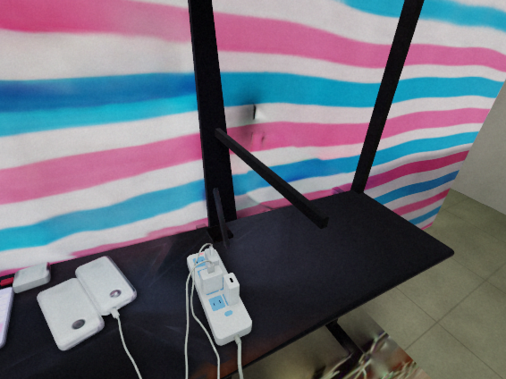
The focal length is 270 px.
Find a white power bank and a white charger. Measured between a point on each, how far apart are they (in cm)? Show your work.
White power bank: pixel (104, 288), depth ≈ 56.7 cm
White charger: pixel (233, 290), depth ≈ 53.6 cm
Gap in the image plane ≈ 27.5 cm
Depth gap = 56.7 - 53.6 = 3.1 cm
Total distance = sqrt(gap in the image plane^2 + depth gap^2) = sqrt(27.5^2 + 3.1^2) = 27.7 cm
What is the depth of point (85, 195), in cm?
57.2
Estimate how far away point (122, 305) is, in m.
0.556
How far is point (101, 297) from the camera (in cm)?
54.9
